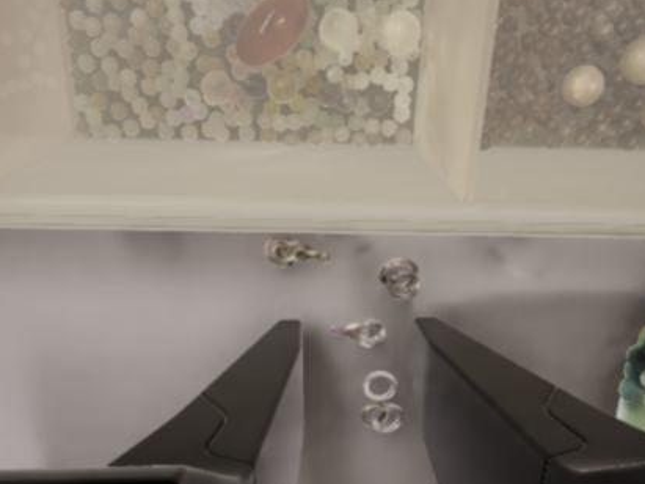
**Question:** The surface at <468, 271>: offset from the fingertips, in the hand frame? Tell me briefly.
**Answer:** It's 0.8 in right, 0.5 in up and 0.2 in forward.

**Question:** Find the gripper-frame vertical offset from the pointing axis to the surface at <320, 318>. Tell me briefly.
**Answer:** A correction of 0.1 in up.

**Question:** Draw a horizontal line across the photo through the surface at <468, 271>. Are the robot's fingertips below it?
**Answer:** Yes.

